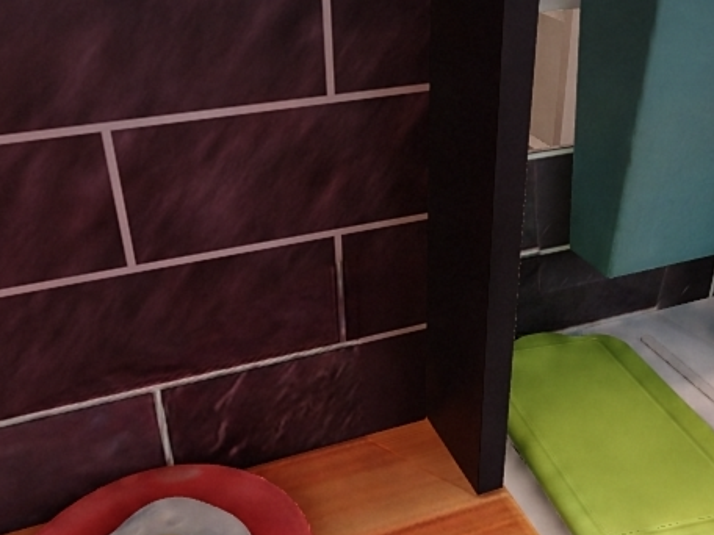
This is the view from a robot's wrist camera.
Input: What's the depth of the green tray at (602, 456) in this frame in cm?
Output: Roughly 28.2 centimeters.
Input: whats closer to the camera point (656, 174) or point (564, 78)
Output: Point (656, 174) is closer.
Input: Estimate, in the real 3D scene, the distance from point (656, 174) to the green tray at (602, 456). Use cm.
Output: My estimate is 10.8 centimeters.
